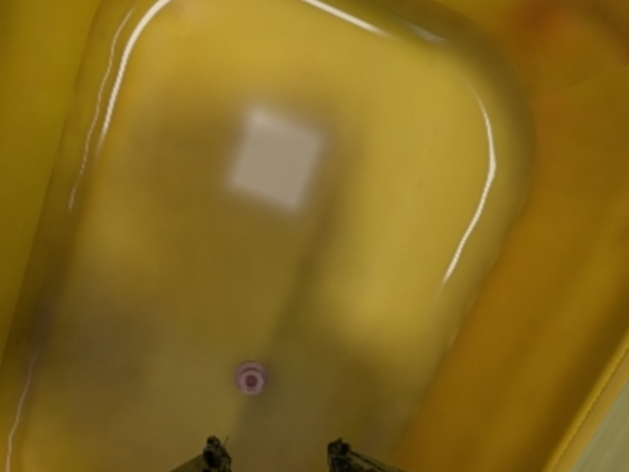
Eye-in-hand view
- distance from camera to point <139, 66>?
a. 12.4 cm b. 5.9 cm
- a
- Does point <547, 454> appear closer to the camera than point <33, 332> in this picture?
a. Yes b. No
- a
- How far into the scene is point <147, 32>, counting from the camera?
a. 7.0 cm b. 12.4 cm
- b
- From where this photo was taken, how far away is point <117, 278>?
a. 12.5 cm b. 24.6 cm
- a
